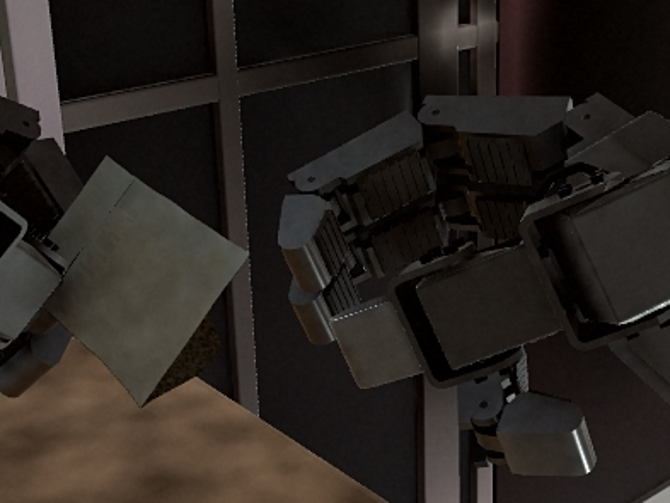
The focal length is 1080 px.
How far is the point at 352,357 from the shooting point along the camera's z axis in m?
0.305

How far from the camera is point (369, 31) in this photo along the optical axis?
926mm

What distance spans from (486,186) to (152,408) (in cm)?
20.9

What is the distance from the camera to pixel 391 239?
0.410 metres

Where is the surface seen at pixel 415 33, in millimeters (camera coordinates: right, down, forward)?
(71, -194, 954)

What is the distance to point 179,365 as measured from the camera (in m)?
0.323

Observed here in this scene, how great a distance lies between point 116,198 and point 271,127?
0.545m

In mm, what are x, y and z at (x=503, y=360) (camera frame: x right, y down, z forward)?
(43, 28, 286)

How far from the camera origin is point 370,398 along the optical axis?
1047 mm

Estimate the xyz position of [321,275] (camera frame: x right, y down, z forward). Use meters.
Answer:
(-0.005, 0.008, 0.380)

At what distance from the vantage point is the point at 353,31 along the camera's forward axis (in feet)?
3.002

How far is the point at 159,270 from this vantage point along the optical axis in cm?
33.8

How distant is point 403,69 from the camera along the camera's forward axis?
0.963 m

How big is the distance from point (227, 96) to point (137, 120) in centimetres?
7.8

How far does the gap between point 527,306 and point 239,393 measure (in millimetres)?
668

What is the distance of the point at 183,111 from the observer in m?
0.825

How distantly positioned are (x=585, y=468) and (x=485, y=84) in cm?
69.7
